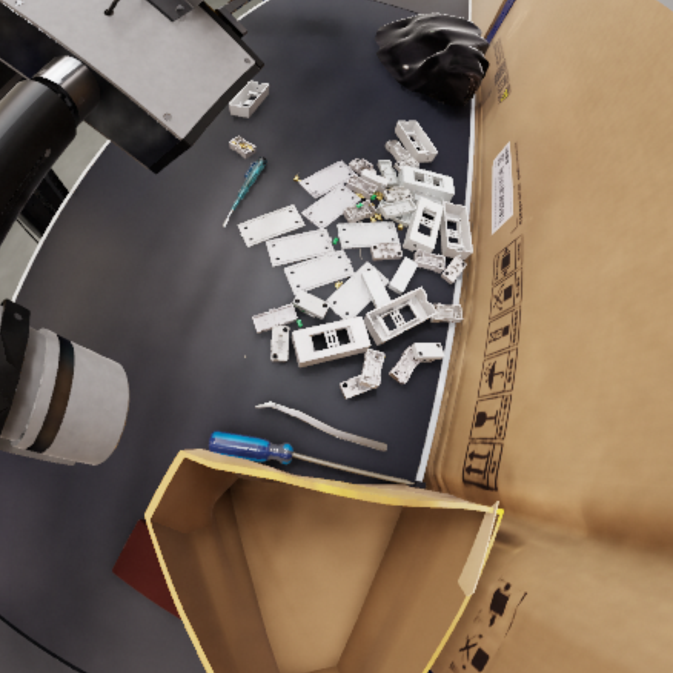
please estimate depth for the black bag at x=454, y=48
The camera is separated from the black bag at x=454, y=48 by 43.7 cm.
Could you estimate how far the surface at x=378, y=351 is from the camera?
The range from the camera to the surface at x=378, y=351 is 38.6 cm.
Depth of the surface at x=603, y=430 from the viewer?
Looking through the camera, the surface at x=603, y=430 is about 15.2 cm away.
From the camera, how far is the white slotted housing at x=427, y=243?
The camera is separated from the white slotted housing at x=427, y=243 by 40.9 cm.
So how far is the white slotted housing at x=427, y=243 from the black bag at x=454, y=48?
The distance from the white slotted housing at x=427, y=243 to the black bag at x=454, y=48 is 41.4 cm.
Estimate how far from the lens the surface at x=59, y=543 is.
The photo places the surface at x=59, y=543 at a depth of 26.2 cm.
quick check: the surface at x=506, y=435 or the surface at x=586, y=326 closer to cam?
Comparing how far the surface at x=506, y=435 and the surface at x=586, y=326 are from the camera, the nearer is the surface at x=586, y=326.
Depth estimate for the surface at x=228, y=503, please.
In this image, the depth of the surface at x=228, y=503 is roughly 29.9 cm.
